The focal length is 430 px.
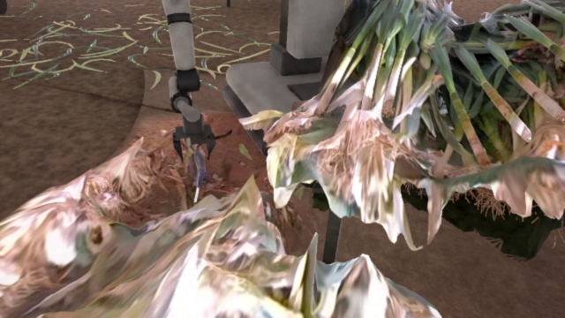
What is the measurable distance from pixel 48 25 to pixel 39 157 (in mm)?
1628

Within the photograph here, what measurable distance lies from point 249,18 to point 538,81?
7.742 ft

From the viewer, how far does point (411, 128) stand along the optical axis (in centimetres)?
91.0

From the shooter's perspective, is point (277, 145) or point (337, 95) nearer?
point (277, 145)

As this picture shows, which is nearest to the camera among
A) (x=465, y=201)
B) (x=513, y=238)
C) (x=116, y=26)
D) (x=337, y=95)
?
(x=513, y=238)

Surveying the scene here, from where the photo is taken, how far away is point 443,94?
101.7 centimetres

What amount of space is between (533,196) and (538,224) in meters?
0.178

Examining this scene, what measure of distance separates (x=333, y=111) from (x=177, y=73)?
1.425ft

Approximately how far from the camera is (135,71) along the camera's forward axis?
201.7cm

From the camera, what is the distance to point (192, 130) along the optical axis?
3.994ft

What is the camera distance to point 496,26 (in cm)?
117.7

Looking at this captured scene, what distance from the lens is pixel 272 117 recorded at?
97.9cm

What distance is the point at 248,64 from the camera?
1.612m

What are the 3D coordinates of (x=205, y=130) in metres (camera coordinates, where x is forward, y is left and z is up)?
(1.255, 0.226, 0.084)

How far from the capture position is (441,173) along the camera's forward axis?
0.827 m

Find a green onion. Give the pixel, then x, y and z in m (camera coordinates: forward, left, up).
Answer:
(391, 11), at (1.177, -0.299, 0.403)

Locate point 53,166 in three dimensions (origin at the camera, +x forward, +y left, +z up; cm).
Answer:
(131.1, 69.9, -2.3)

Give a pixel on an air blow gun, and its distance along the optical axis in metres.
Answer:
(199, 156), 1.348 metres

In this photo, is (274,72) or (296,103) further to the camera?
(274,72)
